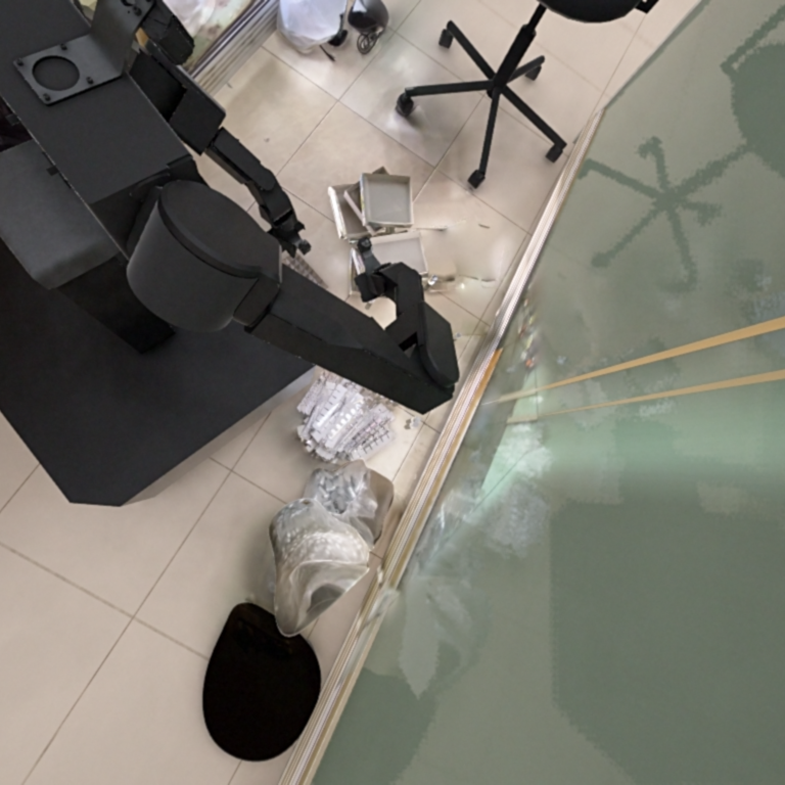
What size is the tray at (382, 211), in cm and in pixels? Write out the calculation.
Physical size ≈ 15.4 cm
Edge pixels: (386, 175), (386, 226)
Apparent size = 226 − 175 = 51 px
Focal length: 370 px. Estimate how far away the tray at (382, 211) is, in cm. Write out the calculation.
Depth = focal length × physical size ÷ apparent size = 370 × 15.4 ÷ 51 = 111.7 cm
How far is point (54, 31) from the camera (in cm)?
37.0
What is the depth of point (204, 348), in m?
0.809
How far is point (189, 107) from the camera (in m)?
0.756
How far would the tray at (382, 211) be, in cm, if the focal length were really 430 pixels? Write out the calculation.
Depth = focal length × physical size ÷ apparent size = 430 × 15.4 ÷ 51 = 129.8 cm
